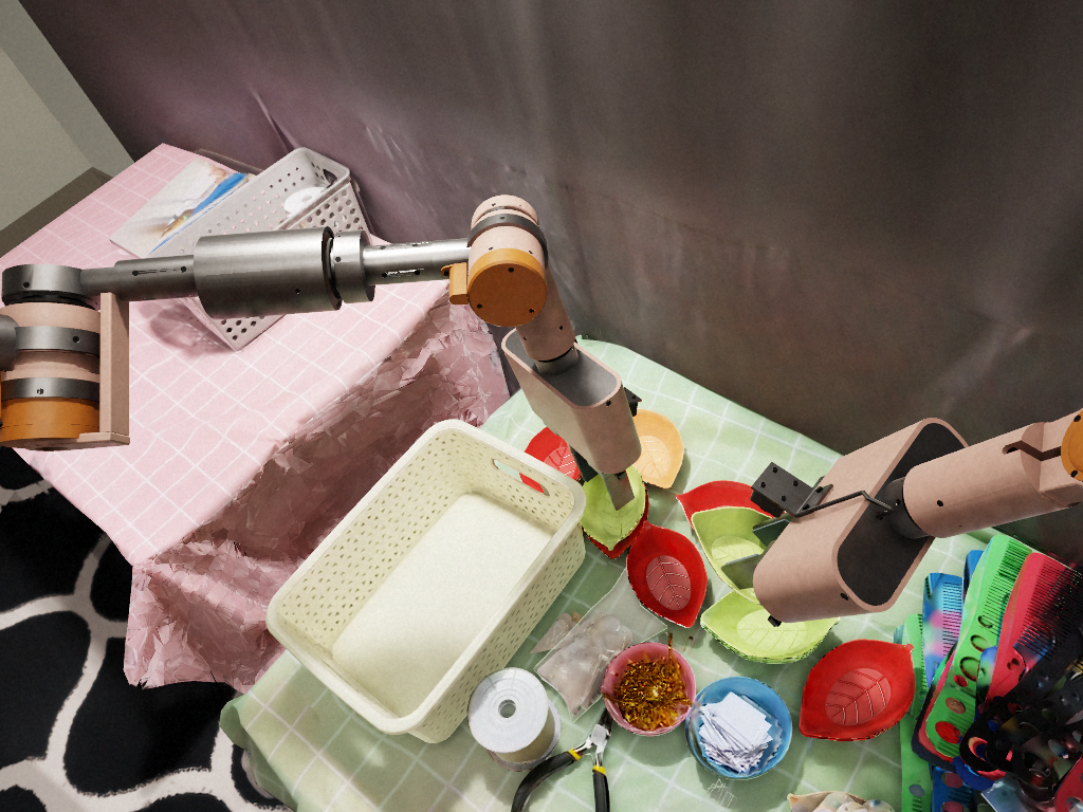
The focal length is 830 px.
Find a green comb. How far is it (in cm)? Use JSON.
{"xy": [993, 604], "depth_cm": 70.0}
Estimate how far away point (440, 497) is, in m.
0.90
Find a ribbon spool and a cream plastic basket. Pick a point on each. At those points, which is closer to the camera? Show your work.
Ribbon spool: pixel (507, 700), depth ≈ 71.2 cm
Cream plastic basket: pixel (365, 604), depth ≈ 86.2 cm
Compare the depths: 71.2 < 86.2
Closer to the camera: ribbon spool
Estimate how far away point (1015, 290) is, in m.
0.56
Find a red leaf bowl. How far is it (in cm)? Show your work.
Position in the image: (832, 706)
Opposite edges: (853, 738), (863, 638)
Apparent size = √((863 − 853)² + (738 − 638)²) = 100 px
Physical size ≈ 8.2 cm
Distance = focal length × physical size / apparent size = 830 × 8.2 / 100 = 68.1 cm
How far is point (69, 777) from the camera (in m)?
1.24
